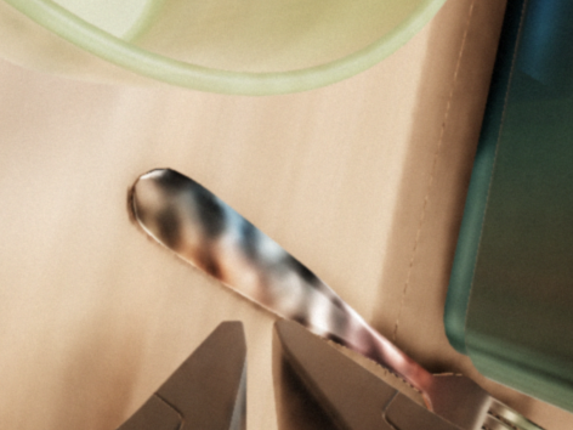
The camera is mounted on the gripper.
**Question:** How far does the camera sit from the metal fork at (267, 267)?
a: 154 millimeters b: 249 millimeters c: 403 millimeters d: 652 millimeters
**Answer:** a

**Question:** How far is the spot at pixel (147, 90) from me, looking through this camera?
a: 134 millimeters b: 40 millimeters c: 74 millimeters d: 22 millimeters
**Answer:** a

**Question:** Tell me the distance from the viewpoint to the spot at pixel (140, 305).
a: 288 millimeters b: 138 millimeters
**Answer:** b

